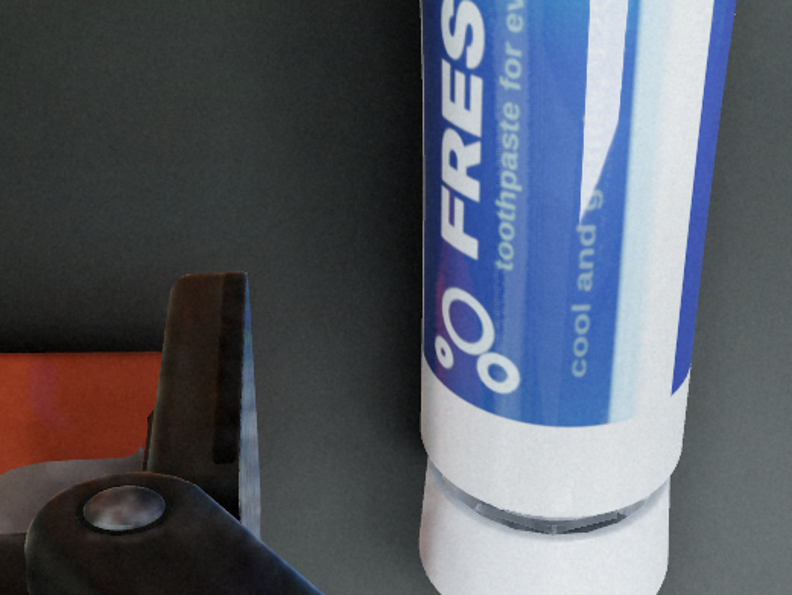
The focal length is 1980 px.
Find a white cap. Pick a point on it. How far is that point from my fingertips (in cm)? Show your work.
Where the fingertips would meet: at (663, 327), depth ~ 17.3 cm
White cap: at (554, 577), depth ~ 24.8 cm
Forward = object depth - fingertip depth = 24.8 - 17.3 = 7.5 cm
Right of the fingertips ~ -0.2 cm
Down from the fingertips ~ 4.2 cm
Straight-line distance = sqrt(forward**2 + right**2 + down**2) = sqrt(7.5**2 + (-0.2)**2 + 4.2**2) = 8.6 cm
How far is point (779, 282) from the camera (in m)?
0.276
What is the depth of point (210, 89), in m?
0.267
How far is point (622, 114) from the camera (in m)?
0.215
